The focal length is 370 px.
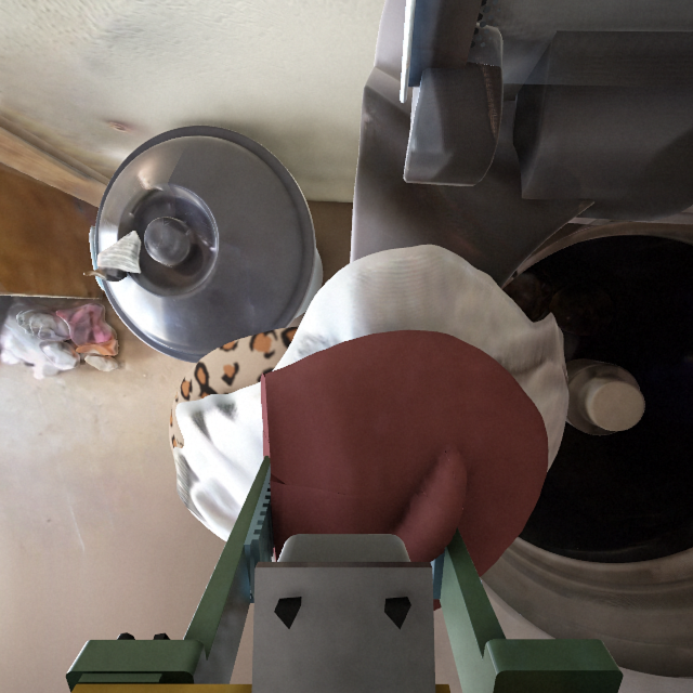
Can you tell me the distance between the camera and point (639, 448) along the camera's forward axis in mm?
746

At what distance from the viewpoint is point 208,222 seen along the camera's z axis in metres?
0.640

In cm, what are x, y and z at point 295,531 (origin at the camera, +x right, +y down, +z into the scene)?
(-1.7, 6.2, 12.5)

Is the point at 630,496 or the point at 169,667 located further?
the point at 630,496

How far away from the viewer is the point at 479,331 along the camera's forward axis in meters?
0.190

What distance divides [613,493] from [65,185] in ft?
4.828

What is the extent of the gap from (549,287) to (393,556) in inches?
30.83

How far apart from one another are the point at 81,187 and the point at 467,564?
1257 mm

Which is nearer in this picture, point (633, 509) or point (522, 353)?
point (522, 353)

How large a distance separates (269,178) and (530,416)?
0.657 m

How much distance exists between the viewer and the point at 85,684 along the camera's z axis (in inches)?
2.90

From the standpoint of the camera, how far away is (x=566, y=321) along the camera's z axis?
80.7 cm

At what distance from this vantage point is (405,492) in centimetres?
12.0

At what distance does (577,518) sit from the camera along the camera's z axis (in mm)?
688

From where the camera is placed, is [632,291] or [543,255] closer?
[543,255]

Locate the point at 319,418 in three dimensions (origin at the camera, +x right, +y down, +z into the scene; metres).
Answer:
(-0.009, 0.024, 0.122)

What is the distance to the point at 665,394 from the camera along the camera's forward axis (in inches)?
29.07

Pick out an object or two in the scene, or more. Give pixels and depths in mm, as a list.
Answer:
- wooden board (50, 168): 875 mm
- mauve rag (93, 322): 1291 mm
- grey bin lid (177, 249): 618 mm
- white rag (53, 349): 1299 mm
